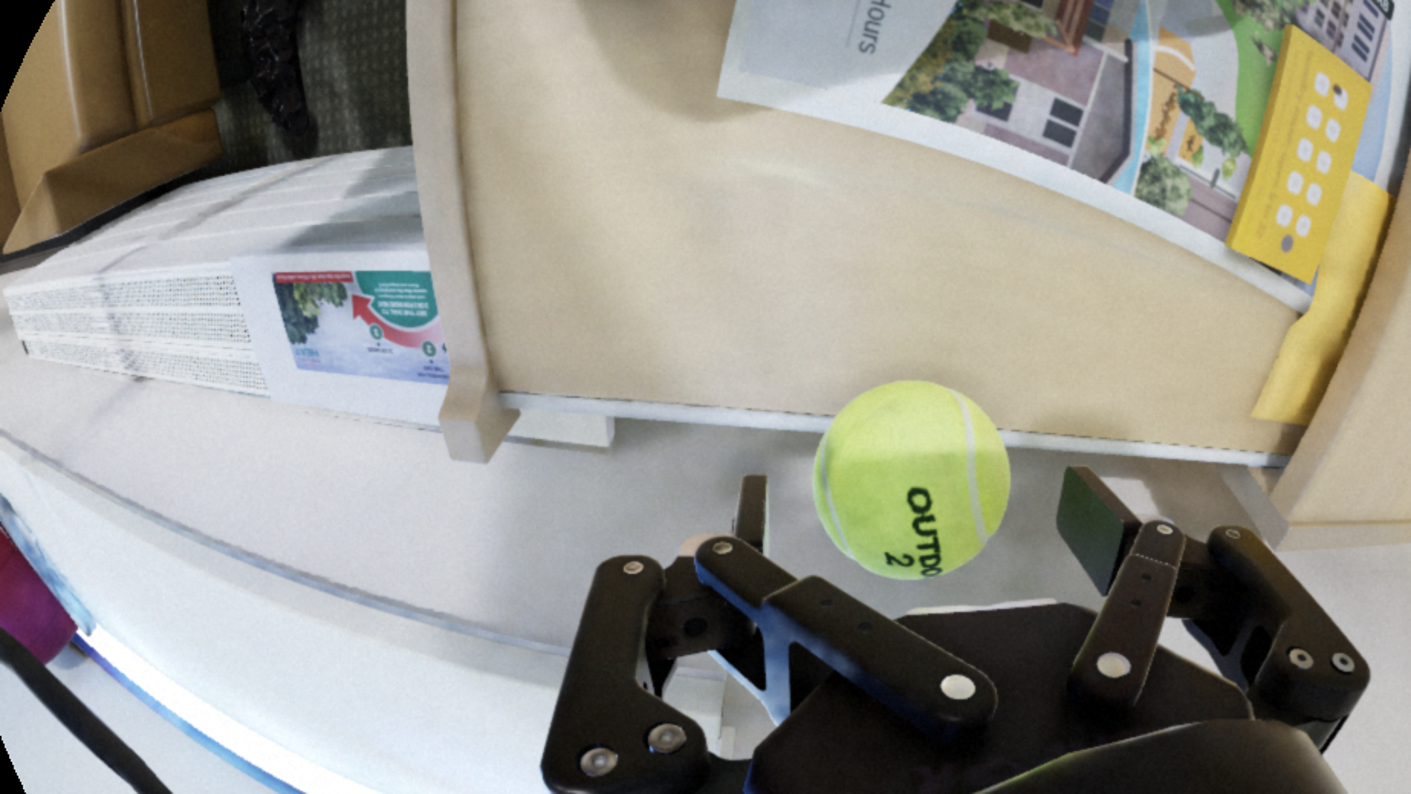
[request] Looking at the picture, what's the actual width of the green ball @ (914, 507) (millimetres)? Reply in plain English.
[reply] In reality, the green ball @ (914, 507) is 62 mm wide.
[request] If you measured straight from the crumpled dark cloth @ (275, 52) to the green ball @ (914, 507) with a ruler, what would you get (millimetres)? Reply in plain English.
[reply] From the crumpled dark cloth @ (275, 52) to the green ball @ (914, 507) it is 1300 mm.
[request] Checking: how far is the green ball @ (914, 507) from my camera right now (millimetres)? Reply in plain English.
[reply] The camera sees the green ball @ (914, 507) at a depth of 159 mm.
